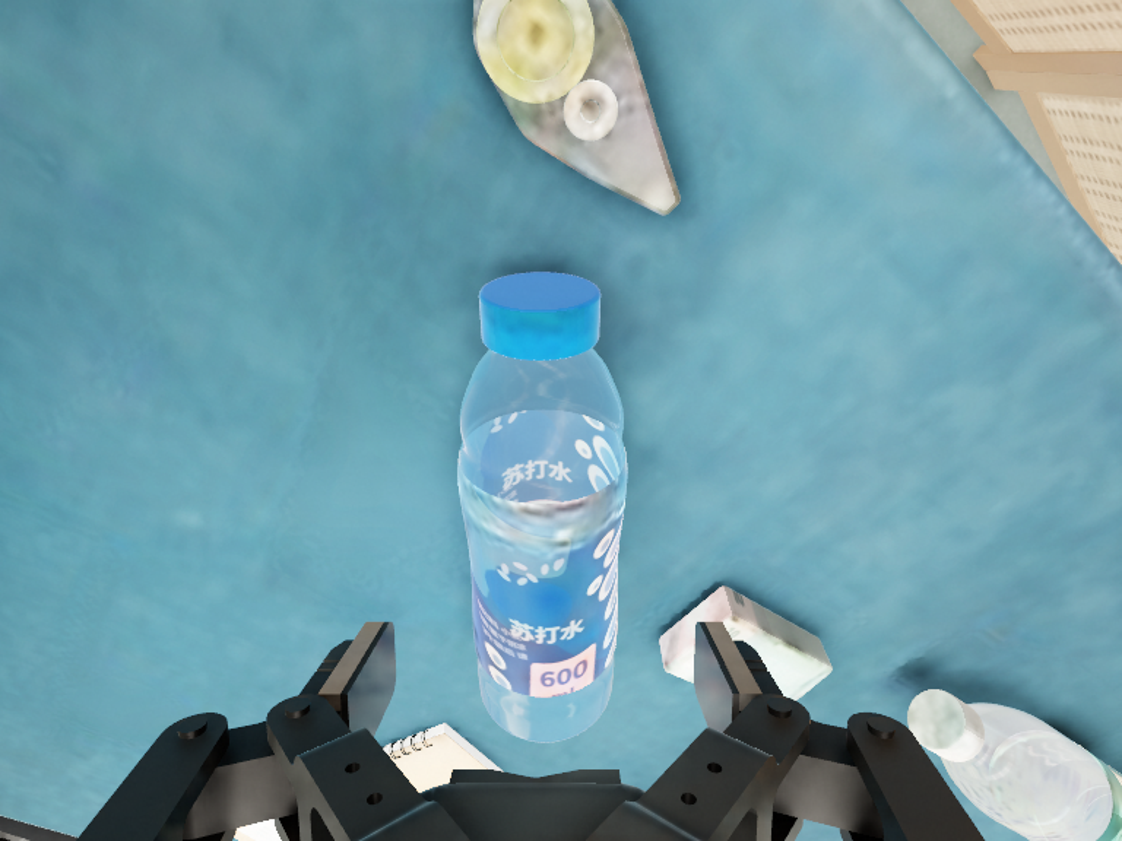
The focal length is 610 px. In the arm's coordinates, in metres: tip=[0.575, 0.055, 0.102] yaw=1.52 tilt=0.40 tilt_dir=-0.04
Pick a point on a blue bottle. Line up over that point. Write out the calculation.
Blue bottle: pixel (563, 555)
Where the gripper would land: (547, 536)
Error right in the picture ~ 0.007 m
Error up in the picture ~ -0.011 m
Picture right, in the arm's axes = (cos(yaw), sin(yaw)) = (cos(1.52), sin(1.52)) = (0.051, 0.999)
Picture up, in the arm's axes = (-sin(yaw), cos(yaw)) = (-0.999, 0.051)
Move = error right * picture right + error up * picture up = 0.007 * (0.051, 0.999) + (-0.011) * (-0.999, 0.051) = (0.011, 0.006) m
Target = tip + move = (0.575, 0.055) + (0.011, 0.006) = (0.586, 0.061) m
Length of the move = sqrt(0.011**2 + 0.006**2) = 0.013 m
Lined up before the move (within 0.02 m)? 0.013 < 0.02, so yes
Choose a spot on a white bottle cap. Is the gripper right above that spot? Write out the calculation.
White bottle cap: pixel (957, 727)
Where the gripper would land: (547, 536)
Error right in the picture ~ 0.217 m
Error up in the picture ~ -0.159 m
Picture right, in the arm's axes = (cos(yaw), sin(yaw)) = (cos(1.52), sin(1.52)) = (0.051, 0.999)
Picture up, in the arm's axes = (-sin(yaw), cos(yaw)) = (-0.999, 0.051)
Move = error right * picture right + error up * picture up = 0.217 * (0.051, 0.999) + (-0.159) * (-0.999, 0.051) = (0.170, 0.209) m
Target = tip + move = (0.575, 0.055) + (0.170, 0.209) = (0.745, 0.264) m
Length of the move = sqrt(0.170**2 + 0.209**2) = 0.269 m
Lined up (within 0.02 m)? 0.269 >= 0.02, so no
